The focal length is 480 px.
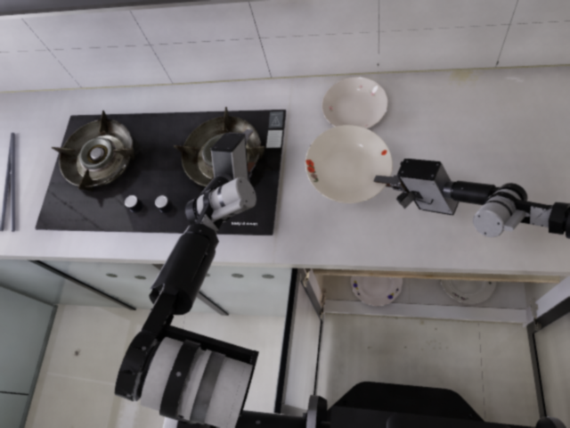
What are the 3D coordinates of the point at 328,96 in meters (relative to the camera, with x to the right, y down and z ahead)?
(0.126, -0.343, 1.404)

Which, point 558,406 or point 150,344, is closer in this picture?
point 150,344

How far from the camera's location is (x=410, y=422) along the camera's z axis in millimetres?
605

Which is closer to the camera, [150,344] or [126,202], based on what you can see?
[150,344]

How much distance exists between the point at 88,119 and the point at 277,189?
0.698 metres

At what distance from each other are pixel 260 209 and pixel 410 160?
463 millimetres

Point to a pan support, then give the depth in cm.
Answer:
[65,156], 147.2 cm

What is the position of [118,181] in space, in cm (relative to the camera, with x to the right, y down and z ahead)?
(-50.0, -9.7, 143.6)

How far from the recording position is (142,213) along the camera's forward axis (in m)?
1.376

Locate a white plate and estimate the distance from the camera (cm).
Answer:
[358, 152], 116.4 cm

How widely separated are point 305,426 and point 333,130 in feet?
2.178

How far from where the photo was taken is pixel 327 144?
3.816 ft

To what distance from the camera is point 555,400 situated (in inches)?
60.50

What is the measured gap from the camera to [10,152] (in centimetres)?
154.8

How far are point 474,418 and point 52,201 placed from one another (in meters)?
1.437

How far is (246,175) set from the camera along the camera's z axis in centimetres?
102.2

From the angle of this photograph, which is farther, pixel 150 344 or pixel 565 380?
pixel 565 380

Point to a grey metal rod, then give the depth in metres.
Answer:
[10, 163], 1.534 metres

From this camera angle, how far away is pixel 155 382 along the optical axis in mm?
536

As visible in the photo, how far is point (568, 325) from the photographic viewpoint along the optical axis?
141.9cm
